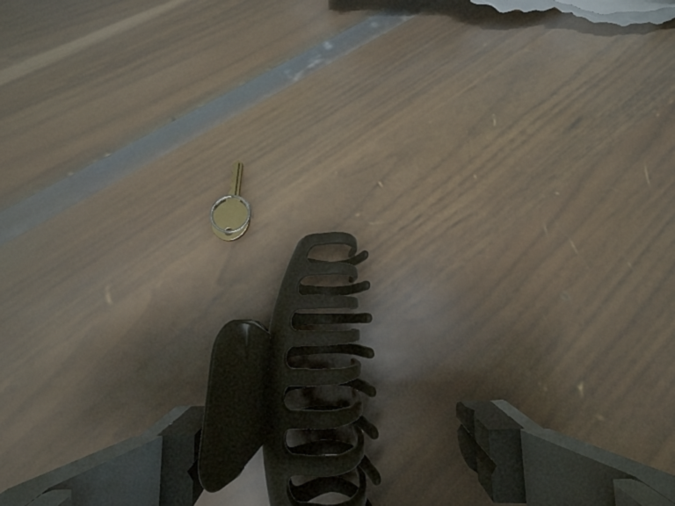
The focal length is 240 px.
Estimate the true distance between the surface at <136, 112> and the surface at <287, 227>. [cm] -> 11.6 cm
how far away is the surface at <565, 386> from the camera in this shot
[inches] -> 4.1 in
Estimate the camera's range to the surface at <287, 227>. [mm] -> 120 mm
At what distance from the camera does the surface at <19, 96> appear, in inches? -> 5.5 in
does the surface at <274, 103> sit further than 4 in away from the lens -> yes
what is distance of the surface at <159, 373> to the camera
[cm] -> 10.1 cm
